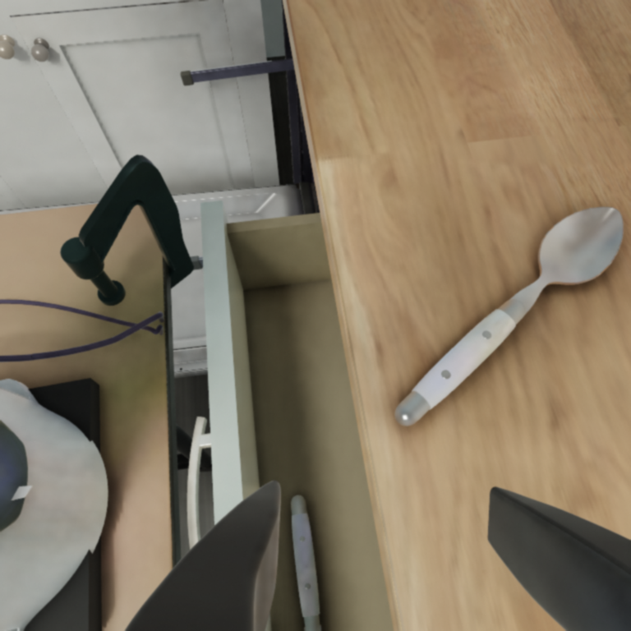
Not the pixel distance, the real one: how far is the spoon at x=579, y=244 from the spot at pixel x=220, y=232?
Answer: Around 25.3 centimeters, point to point.
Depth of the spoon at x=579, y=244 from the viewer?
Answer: Roughly 27.7 centimeters from the viewpoint.
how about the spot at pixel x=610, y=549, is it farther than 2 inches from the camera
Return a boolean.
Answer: True
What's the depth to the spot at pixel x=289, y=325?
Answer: The spot at pixel x=289, y=325 sits about 48.1 centimeters away.
